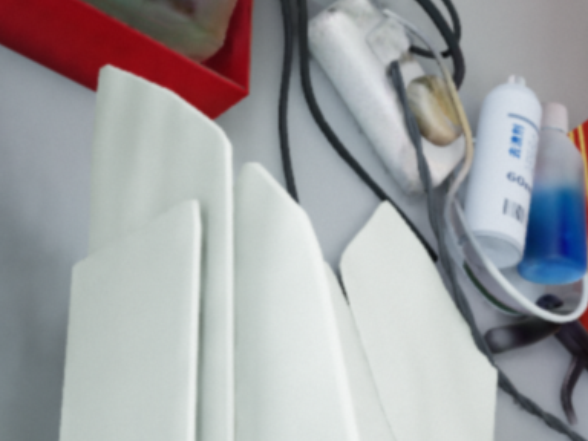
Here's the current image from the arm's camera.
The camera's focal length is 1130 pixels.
Which sits closer to the camera, the cable seen at (x=454, y=247) or the white cloth seen at (x=337, y=414), in this frame?
=> the white cloth
Is the surface at (x=331, y=417) located more distant from the camera compared to the white bottle seen at (x=489, y=195)? Yes or no?
=> no
Between the surface at (x=564, y=124) and the surface at (x=392, y=285), which is nearer the lens?
=> the surface at (x=392, y=285)
If I drew a straight line from the white cloth seen at (x=337, y=414) to the cable seen at (x=454, y=247), how long would it be (cm)?
=> about 46.0 centimetres
